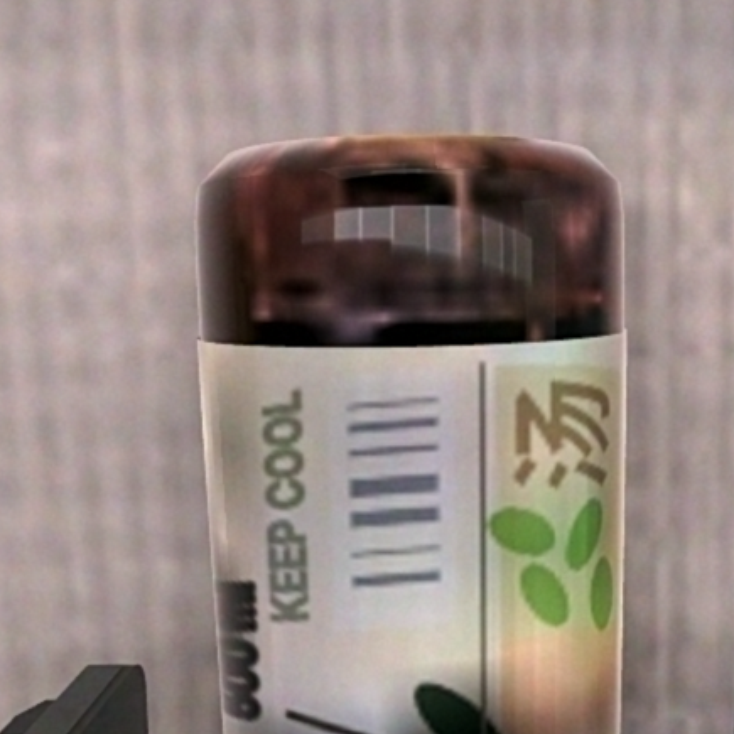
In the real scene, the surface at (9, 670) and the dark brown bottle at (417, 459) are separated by 0.115 metres, point to point.
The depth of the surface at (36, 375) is 0.189 metres.
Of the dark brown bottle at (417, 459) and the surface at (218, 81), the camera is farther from the surface at (218, 81).
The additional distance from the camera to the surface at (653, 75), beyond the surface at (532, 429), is 0.053 metres.
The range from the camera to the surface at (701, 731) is 0.186 metres.
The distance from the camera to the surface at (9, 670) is 0.194 metres.
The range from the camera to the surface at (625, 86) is 0.177 metres.
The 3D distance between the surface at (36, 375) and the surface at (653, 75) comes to 0.126 metres.
